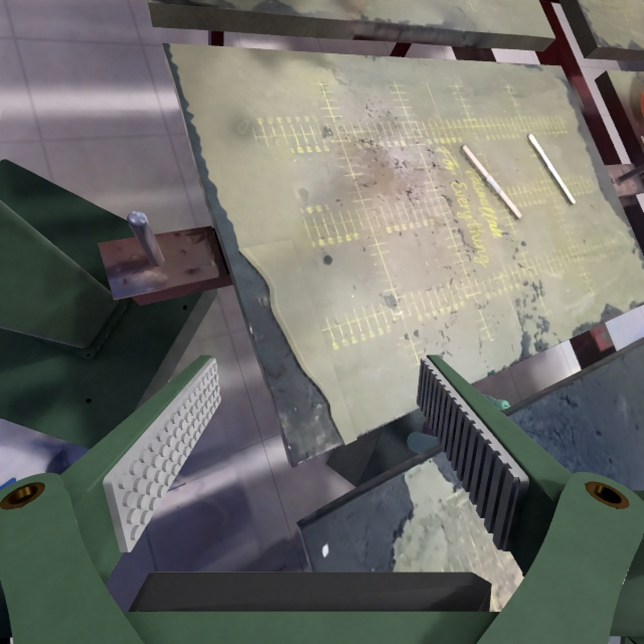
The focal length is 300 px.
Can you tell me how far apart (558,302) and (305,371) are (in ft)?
1.19

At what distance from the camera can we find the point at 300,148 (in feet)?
1.06

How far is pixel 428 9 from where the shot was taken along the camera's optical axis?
0.43 metres

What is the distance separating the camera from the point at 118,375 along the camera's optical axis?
0.75 meters

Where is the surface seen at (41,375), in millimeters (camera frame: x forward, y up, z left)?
(705, -125, 649)

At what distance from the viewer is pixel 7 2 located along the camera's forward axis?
1134 mm

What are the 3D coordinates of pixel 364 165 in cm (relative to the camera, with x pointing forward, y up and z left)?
(34.7, 17.8, -4.9)

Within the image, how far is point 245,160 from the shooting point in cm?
30.2

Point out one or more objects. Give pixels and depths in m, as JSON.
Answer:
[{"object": "wooden stick", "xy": [485, 174], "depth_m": 0.403}, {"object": "white wooden slat", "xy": [564, 189], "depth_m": 0.451}]

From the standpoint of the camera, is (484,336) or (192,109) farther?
(484,336)

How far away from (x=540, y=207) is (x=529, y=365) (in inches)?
57.89

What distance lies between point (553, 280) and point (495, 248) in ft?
0.34

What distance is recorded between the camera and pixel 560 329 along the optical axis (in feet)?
1.30

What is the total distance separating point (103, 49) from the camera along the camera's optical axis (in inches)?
47.76

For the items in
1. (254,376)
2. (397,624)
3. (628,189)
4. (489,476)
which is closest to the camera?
(397,624)

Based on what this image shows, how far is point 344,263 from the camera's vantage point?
31.5cm

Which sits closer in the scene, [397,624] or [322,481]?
[397,624]

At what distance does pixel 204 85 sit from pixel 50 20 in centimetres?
156.9
